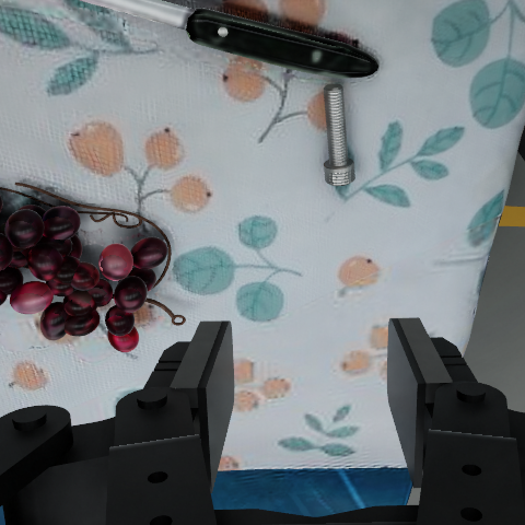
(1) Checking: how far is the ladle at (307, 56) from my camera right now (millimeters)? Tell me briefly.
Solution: Depth: 304 millimeters.
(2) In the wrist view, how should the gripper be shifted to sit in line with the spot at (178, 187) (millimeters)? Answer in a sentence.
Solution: You'd go 67 millimeters left and 7 millimeters up.
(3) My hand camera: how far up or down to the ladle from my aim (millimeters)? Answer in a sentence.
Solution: That's 72 millimeters up, gripper frame.
